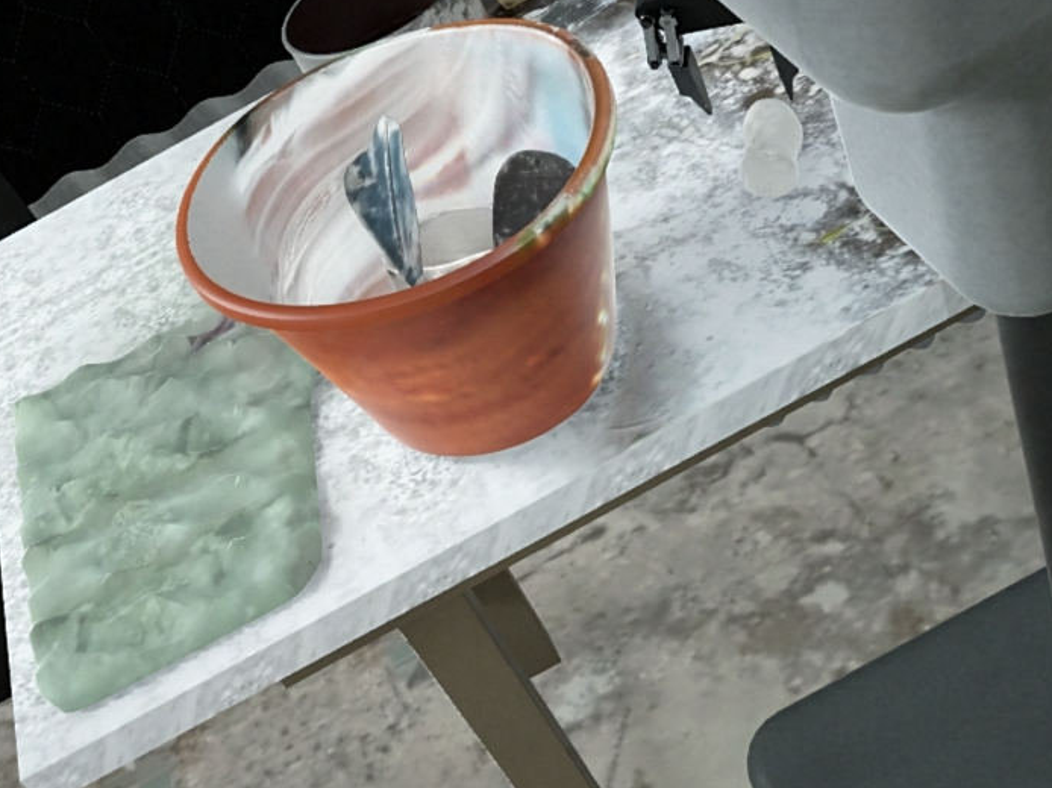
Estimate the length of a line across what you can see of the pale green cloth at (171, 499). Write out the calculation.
Physical size ≈ 22.2 cm
Edge pixels: (21, 562), (313, 441)
Size in the image = √((313 − 21)² + (562 − 441)²) = 316 px
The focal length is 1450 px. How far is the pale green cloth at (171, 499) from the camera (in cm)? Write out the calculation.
Depth = focal length × physical size / size in the image = 1450 × 22.2 / 316 = 101.9 cm
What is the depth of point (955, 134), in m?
0.589
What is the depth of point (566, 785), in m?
1.215
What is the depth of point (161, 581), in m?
0.956
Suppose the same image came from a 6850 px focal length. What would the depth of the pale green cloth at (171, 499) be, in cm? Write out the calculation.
Depth = focal length × physical size / size in the image = 6850 × 22.2 / 316 = 481.2 cm
